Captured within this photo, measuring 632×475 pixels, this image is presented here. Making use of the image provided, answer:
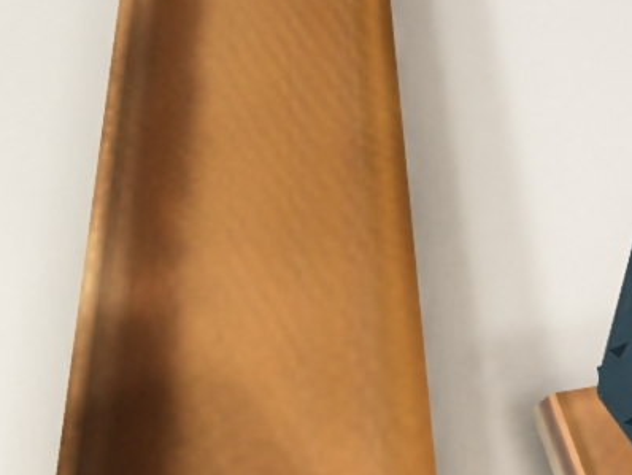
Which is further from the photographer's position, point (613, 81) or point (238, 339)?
point (613, 81)

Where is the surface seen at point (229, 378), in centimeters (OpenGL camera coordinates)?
(-1.1, -1.8, -8.9)

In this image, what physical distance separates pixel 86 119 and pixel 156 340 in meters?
0.07

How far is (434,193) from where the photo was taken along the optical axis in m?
0.14

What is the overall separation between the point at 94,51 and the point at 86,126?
2.0 cm

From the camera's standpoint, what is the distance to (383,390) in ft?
0.30

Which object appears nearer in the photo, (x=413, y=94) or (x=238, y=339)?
(x=238, y=339)

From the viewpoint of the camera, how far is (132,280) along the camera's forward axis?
0.10 m

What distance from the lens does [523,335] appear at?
0.13m

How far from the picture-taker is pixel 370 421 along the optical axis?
88 millimetres

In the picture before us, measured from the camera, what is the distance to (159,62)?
11.5 cm

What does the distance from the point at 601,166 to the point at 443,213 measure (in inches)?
1.31

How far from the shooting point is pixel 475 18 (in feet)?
0.53

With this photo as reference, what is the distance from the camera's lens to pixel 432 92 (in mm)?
152

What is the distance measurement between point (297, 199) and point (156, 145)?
23 millimetres

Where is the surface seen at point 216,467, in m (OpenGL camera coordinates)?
(-0.012, -0.028, -0.084)

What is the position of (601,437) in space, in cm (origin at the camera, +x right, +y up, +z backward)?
(4.1, -2.9, -10.7)

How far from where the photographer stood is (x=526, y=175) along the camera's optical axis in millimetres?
143

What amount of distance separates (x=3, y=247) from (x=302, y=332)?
0.216ft

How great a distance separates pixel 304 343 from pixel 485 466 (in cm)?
4.2
